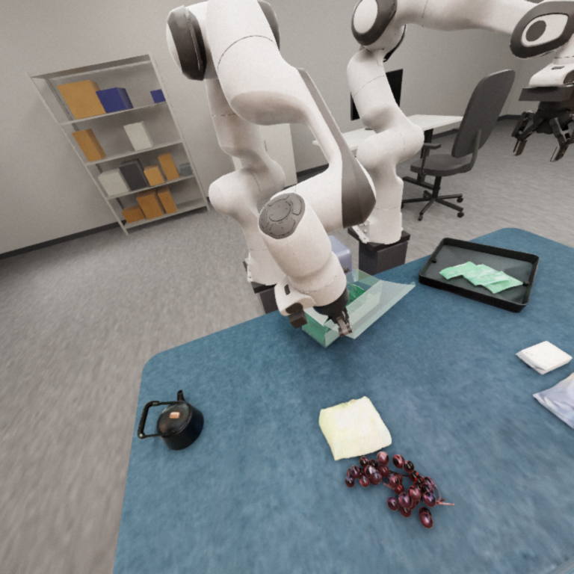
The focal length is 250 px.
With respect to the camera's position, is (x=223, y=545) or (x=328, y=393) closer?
(x=223, y=545)

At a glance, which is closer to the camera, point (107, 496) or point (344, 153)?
point (344, 153)

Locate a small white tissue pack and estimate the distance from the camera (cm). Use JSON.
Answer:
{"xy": [545, 351], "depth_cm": 56.3}

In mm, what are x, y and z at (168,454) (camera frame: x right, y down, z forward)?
(-258, 366, 547)

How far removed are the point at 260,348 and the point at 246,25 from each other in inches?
26.36

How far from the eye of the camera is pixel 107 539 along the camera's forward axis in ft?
3.360

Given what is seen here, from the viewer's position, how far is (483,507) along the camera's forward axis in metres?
0.406

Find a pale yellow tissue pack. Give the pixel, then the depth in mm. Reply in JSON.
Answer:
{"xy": [364, 427], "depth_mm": 500}

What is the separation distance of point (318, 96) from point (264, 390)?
0.608 m

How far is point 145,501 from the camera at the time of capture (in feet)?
1.600

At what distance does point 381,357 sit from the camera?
64.2cm

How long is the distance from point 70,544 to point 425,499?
1470 millimetres

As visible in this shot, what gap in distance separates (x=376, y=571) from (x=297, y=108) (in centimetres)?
70.9

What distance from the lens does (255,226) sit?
0.786 m

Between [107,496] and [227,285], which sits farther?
[227,285]

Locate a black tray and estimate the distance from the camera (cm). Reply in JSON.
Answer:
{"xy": [519, 297], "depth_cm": 70.7}

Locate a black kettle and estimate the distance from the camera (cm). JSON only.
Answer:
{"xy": [170, 439], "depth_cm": 52.4}

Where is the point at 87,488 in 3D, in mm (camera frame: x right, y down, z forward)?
(-938, 948, 1181)

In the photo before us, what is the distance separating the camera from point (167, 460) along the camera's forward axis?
21.18 inches

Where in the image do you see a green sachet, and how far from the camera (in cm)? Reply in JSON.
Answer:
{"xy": [446, 273], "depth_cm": 82.5}

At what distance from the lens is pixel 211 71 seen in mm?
492

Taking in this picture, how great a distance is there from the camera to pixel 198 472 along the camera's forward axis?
0.511 m
